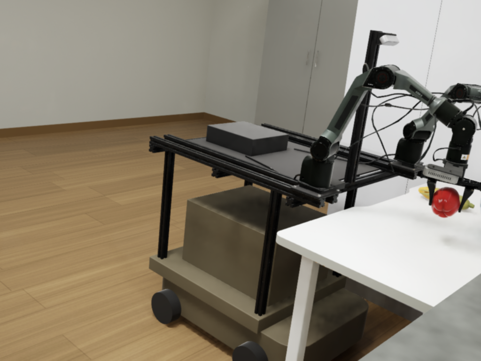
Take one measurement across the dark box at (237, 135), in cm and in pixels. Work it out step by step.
Actual size ≈ 34.5 cm
Endpoints: (207, 127), (286, 150)
Apparent size = √((286 − 207)² + (150 − 127)²) = 82 px
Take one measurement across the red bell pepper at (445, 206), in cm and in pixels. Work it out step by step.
Actual size ≈ 9.1 cm
Endpoints: (443, 218), (449, 187)
Apparent size = √((449 − 443)² + (218 − 187)²) = 32 px
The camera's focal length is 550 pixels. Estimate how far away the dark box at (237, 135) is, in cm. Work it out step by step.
Depth = focal length × actual size ÷ apparent size = 550 × 34.5 ÷ 82 = 231.4 cm
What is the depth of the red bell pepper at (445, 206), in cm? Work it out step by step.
Depth = focal length × actual size ÷ apparent size = 550 × 9.1 ÷ 32 = 156.4 cm
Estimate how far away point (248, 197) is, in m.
2.45
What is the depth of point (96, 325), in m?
2.31
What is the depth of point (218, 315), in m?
2.20
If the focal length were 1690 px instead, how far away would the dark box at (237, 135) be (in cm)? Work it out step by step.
Depth = focal length × actual size ÷ apparent size = 1690 × 34.5 ÷ 82 = 711.0 cm
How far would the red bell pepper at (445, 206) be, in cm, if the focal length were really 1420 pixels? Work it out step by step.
Depth = focal length × actual size ÷ apparent size = 1420 × 9.1 ÷ 32 = 403.8 cm
